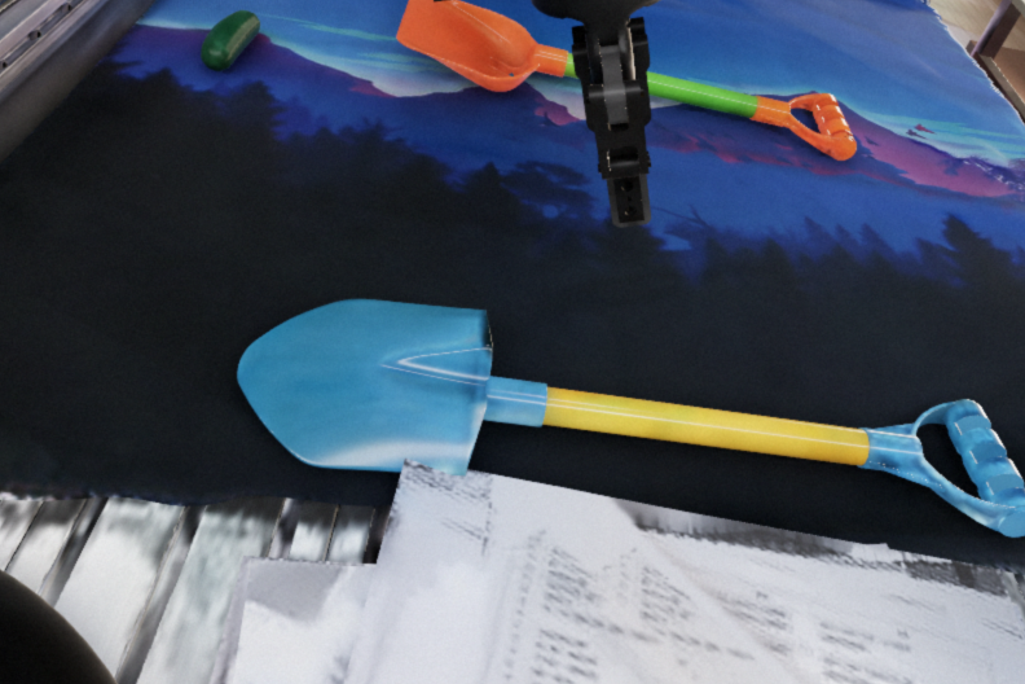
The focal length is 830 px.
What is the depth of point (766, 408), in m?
0.472
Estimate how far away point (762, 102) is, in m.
0.709
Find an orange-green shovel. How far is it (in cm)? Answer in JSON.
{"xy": [485, 39], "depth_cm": 71.4}
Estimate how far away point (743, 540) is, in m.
0.392
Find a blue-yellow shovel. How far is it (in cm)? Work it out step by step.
Pixel: (404, 369)
Endpoints: (237, 372), (1005, 449)
Span in the image = sqrt((1005 - 237)**2 + (449 - 372)**2) = 772 px
Physical span ~ 40.5 cm
Distance from the camera = focal length * physical span / span in the image = 830 * 40.5 / 772 = 43.5 cm
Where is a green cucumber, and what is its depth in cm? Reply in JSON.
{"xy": [223, 51], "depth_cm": 60.9}
